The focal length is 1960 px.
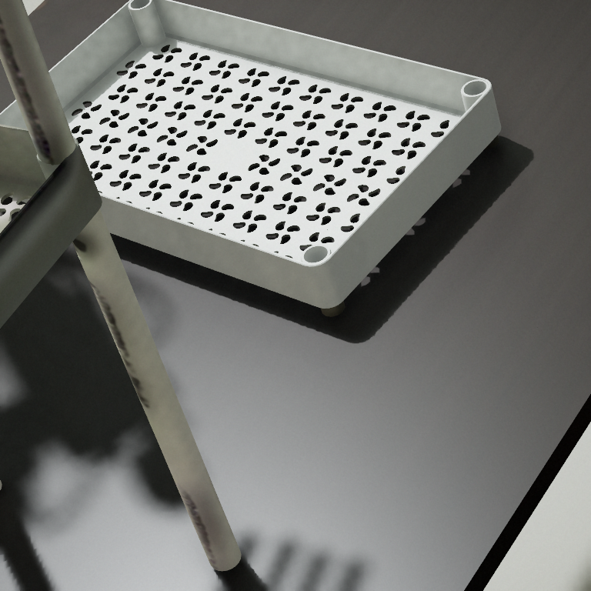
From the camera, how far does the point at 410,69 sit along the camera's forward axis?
1215 millimetres

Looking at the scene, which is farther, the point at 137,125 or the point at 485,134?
the point at 137,125

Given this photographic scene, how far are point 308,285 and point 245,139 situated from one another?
17.6 centimetres

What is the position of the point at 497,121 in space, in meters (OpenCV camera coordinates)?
(0.122, -0.105, 1.185)

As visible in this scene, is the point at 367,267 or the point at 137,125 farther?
the point at 137,125

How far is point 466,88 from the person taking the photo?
1.179 meters

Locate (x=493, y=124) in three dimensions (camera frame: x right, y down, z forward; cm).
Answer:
(11.9, -10.3, 118.2)

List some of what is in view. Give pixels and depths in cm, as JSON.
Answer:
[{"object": "white perforated panel", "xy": [247, 48], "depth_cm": 131.1}, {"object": "white shelf rack", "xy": [38, 242], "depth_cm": 81.7}]

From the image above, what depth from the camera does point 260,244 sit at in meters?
1.167

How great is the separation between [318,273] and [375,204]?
3.61 inches

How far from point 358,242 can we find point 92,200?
0.960 ft

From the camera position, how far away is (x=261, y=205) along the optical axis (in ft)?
3.917

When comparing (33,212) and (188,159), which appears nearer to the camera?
(33,212)

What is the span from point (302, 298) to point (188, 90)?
0.811ft

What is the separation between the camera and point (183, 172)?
4.065 feet

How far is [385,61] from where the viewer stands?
1226mm

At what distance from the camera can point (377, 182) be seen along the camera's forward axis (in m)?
1.182

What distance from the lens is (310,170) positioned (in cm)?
121.0
